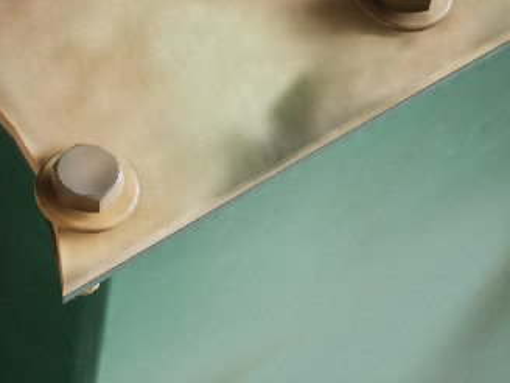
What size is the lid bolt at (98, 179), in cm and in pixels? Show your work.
Physical size: about 1.6 cm
Edges: (53, 173), (124, 183)
Size in the image = sqrt((124 - 53)^2 + (183 - 173)^2) = 72 px
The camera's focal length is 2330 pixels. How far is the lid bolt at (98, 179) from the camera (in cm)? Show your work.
Distance = focal length * physical size / size in the image = 2330 * 1.6 / 72 = 51.8 cm
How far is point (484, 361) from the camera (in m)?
0.864
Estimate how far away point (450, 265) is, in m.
0.774
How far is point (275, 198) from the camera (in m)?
0.657
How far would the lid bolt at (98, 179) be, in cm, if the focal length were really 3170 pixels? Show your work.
Distance = focal length * physical size / size in the image = 3170 * 1.6 / 72 = 70.4 cm
